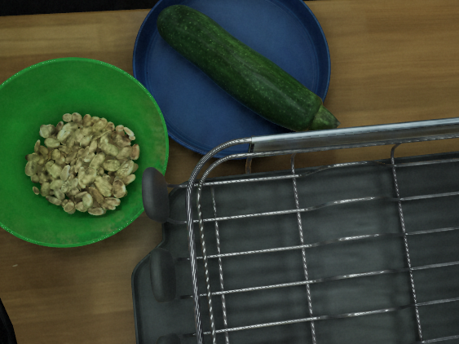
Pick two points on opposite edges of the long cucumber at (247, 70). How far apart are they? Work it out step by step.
Actual span ≈ 4.8 cm
Opposite edges: (230, 96), (260, 53)
Apparent span = √((260 − 230)² + (96 − 53)²) = 52 px
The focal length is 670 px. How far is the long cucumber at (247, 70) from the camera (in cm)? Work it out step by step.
Depth = focal length × actual span / apparent span = 670 × 4.8 / 52 = 61.8 cm
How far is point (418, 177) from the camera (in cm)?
61.9
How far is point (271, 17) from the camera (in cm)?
66.8
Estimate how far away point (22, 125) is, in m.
0.587
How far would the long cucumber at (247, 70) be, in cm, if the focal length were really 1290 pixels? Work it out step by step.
Depth = focal length × actual span / apparent span = 1290 × 4.8 / 52 = 119.1 cm
